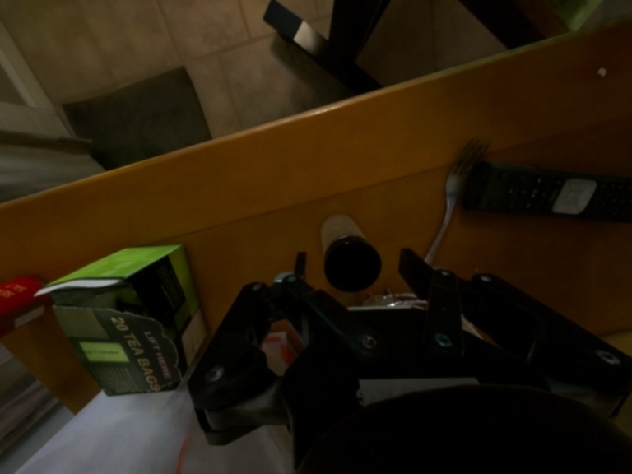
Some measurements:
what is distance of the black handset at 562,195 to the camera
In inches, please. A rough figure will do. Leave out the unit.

8

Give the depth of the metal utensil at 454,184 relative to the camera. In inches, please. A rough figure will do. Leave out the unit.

9

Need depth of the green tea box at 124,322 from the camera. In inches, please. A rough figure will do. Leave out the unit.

7

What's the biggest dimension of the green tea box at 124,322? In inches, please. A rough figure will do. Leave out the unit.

6

